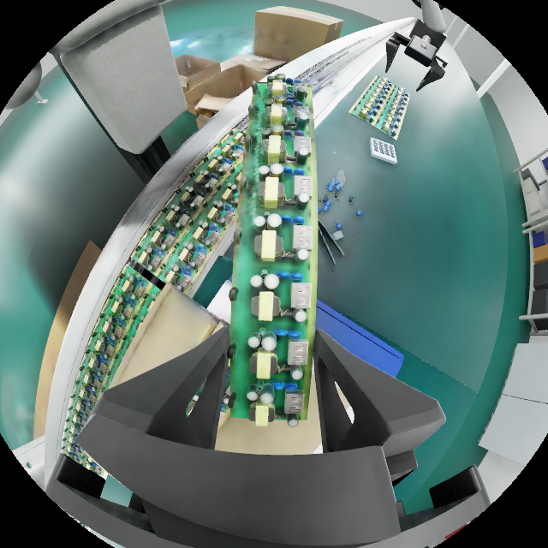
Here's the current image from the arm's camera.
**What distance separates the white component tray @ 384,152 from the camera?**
27.4 cm

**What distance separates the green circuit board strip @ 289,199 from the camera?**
11.6 cm

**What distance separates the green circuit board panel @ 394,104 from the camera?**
30.1 cm

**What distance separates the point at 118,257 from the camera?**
23.7 cm

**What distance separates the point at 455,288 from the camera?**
25.2 cm

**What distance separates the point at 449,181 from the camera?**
29.1 cm

